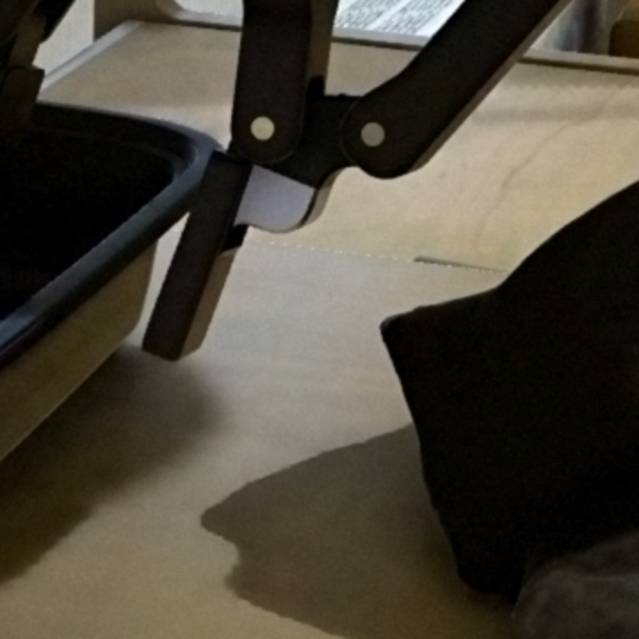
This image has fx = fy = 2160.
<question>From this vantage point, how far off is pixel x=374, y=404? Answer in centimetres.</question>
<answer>Approx. 44.6cm</answer>
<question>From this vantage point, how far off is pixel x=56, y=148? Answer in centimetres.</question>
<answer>Approx. 49.1cm</answer>
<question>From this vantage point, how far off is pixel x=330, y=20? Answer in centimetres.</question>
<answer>Approx. 38.3cm</answer>
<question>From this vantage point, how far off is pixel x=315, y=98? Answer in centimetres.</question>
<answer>Approx. 37.0cm</answer>
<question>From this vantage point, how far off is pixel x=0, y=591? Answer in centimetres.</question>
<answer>Approx. 36.1cm</answer>
